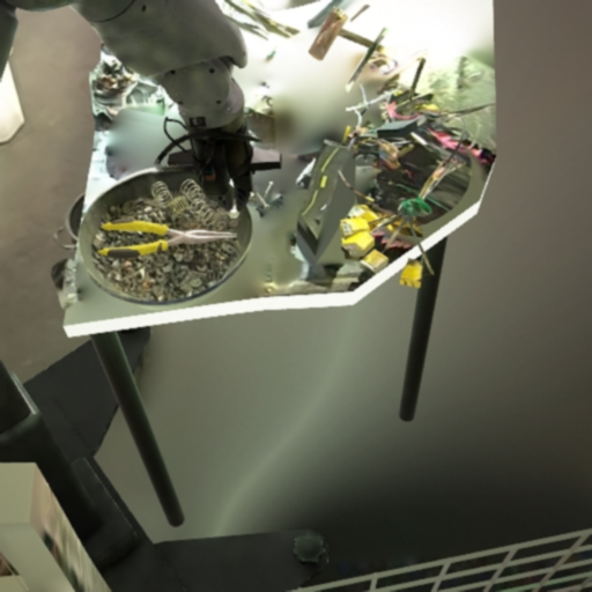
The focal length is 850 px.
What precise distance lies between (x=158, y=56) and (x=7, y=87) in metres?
1.79

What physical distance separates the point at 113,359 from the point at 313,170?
1.427 feet

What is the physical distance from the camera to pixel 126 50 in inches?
33.86

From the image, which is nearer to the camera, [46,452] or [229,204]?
[229,204]

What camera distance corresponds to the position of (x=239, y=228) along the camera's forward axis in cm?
124.5

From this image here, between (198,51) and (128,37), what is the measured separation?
0.262ft

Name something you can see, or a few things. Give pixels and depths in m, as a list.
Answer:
- flat grey-green rectangular slab (323,204): 1.172 m

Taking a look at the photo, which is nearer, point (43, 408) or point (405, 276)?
point (405, 276)

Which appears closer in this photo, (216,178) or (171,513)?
(216,178)

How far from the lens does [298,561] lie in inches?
71.14

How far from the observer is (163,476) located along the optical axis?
170.8cm

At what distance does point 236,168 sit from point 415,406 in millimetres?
1083

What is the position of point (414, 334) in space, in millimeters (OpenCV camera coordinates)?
(245, 80, 1759)

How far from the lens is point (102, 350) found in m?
1.30

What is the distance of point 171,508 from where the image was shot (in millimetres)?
1833

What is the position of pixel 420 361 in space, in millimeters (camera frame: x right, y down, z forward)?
(268, 141, 1835)

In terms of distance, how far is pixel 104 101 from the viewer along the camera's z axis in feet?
4.62

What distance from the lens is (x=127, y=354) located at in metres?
2.12
